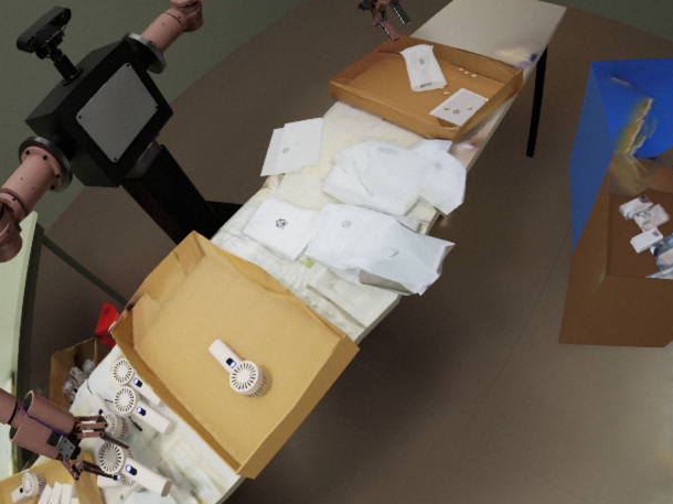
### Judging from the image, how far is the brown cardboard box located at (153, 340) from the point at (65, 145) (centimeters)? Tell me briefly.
Just about 52.4 centimetres.

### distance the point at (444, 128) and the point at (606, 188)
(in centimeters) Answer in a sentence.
My estimate is 66.7 centimetres.

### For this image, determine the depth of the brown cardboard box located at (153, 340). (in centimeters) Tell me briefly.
About 78.9 centimetres from the camera.

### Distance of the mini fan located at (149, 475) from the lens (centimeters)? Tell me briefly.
Close to 51.2 centimetres.

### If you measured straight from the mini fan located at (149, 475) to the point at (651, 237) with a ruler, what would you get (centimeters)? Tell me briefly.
Looks like 148.7 centimetres.

